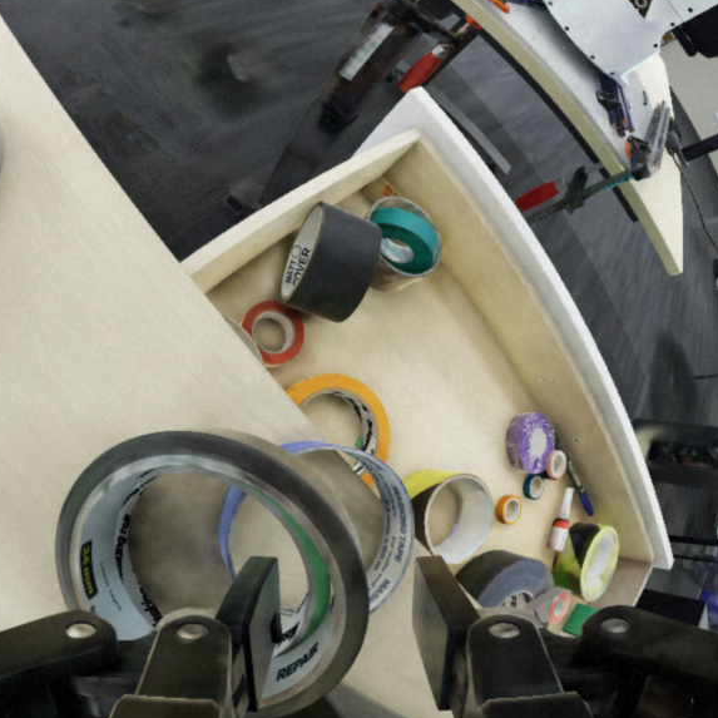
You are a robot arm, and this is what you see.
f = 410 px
(1) please estimate depth for the blue tape seen at x=397, y=554
(Unit: m) Format: JSON
Solution: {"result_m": 0.174}
(2) please estimate depth for the orange masking tape seen at x=369, y=409
(Unit: m) Format: JSON
Solution: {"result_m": 0.342}
(3) please estimate depth for the dark grey tape seen at x=317, y=654
(Unit: m) Format: JSON
Solution: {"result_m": 0.095}
(4) please estimate depth for the small red tape seen at x=287, y=318
(Unit: m) Format: JSON
Solution: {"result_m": 0.326}
(5) please estimate depth for the surface at x=273, y=177
(Unit: m) Format: JSON
Solution: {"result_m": 0.895}
(6) please estimate depth for the surface at x=181, y=311
(Unit: m) Format: JSON
Solution: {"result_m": 0.163}
(7) How far off is the surface at x=414, y=664 from whoever took this picture? (Unit: m) Format: JSON
Solution: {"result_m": 0.189}
